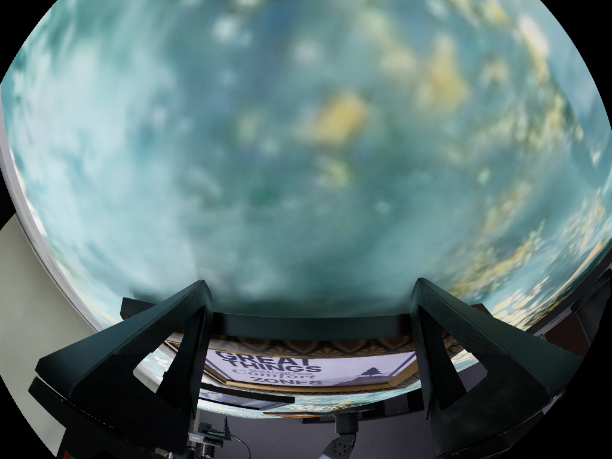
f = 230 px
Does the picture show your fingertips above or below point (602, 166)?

below

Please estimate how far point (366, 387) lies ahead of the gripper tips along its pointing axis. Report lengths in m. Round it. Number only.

0.01

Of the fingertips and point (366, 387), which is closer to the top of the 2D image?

the fingertips

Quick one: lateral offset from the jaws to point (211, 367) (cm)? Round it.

8 left

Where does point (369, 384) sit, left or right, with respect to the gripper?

right

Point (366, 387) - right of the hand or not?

yes

